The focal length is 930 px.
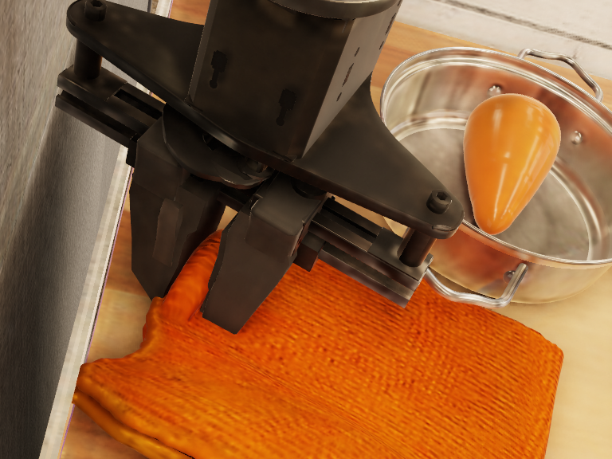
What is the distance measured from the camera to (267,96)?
0.622 ft

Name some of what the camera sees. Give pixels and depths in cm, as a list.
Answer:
- carrot (500,150): 30.3 cm

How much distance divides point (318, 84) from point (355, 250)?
0.150 ft

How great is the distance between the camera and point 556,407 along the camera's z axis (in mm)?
270

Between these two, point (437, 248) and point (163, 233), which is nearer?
point (163, 233)

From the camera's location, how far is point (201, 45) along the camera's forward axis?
192 mm

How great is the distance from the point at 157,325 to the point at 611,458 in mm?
133

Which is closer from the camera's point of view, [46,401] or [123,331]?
[123,331]

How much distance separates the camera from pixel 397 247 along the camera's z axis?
0.21 m

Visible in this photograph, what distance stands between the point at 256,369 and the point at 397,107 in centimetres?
12.6

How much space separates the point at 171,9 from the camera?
34.4 cm

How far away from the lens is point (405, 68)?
0.31 meters

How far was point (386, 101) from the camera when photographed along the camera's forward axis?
0.987 ft

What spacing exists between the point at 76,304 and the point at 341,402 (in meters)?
0.42

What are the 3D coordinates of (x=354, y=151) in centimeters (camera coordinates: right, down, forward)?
(1.1, -1.7, 20.6)

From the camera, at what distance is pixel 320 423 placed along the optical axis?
0.22 metres

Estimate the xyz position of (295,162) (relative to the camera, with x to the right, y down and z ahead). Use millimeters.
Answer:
(-2, -14, 199)

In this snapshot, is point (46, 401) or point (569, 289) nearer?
point (569, 289)
